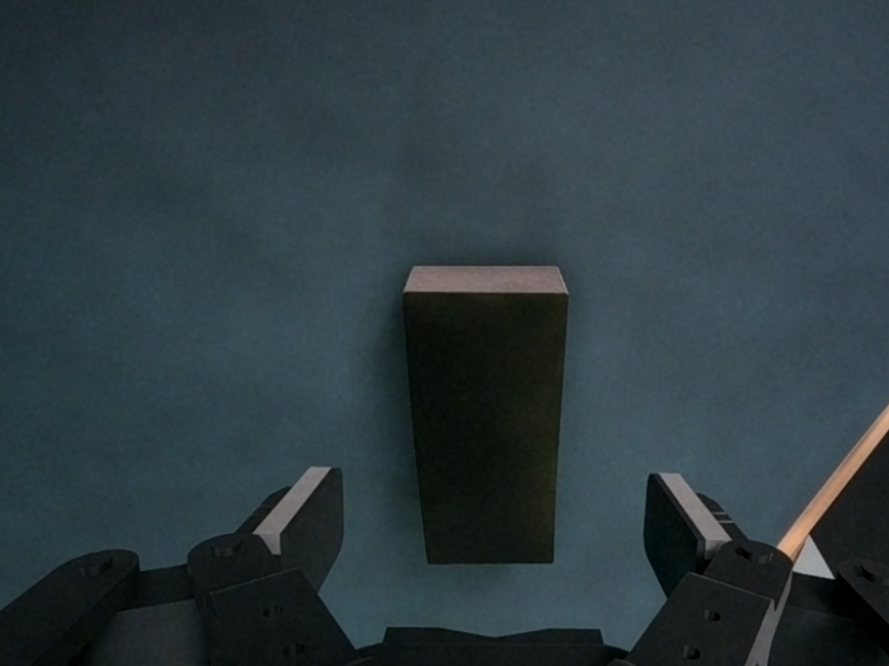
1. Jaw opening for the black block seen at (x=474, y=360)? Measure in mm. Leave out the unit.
47
